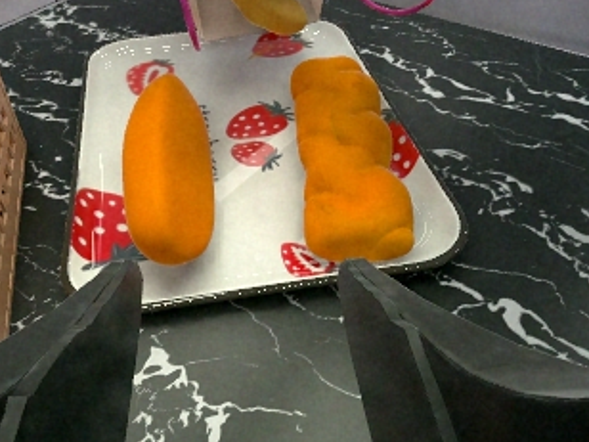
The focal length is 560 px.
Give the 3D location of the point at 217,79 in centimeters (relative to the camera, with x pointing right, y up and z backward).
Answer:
(-7.5, 13.6, -53.0)

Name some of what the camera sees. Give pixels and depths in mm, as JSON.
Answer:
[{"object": "smooth long bread loaf", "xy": [174, 221], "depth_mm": 316}, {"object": "braided long bread", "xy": [352, 186], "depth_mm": 367}]

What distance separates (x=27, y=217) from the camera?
0.400 metres

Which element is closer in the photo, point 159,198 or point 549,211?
point 159,198

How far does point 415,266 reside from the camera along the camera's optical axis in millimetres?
353

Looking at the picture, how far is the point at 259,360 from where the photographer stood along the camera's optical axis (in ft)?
1.057

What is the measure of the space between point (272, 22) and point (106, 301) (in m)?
0.405

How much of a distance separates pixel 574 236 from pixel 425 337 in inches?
13.61

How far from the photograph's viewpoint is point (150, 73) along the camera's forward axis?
538 millimetres

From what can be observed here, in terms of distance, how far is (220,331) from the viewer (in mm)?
335

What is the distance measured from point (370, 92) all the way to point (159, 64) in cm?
22.6

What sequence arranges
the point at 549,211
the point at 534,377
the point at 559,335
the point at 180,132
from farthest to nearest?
1. the point at 549,211
2. the point at 180,132
3. the point at 559,335
4. the point at 534,377

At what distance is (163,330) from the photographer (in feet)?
1.097

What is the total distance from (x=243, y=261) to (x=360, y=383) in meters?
0.238

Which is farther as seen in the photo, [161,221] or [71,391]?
[161,221]

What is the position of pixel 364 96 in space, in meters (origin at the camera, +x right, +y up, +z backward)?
(0.054, 0.098, -0.445)

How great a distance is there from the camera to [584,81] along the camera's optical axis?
1.767 feet

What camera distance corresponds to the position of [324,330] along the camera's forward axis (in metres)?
0.338
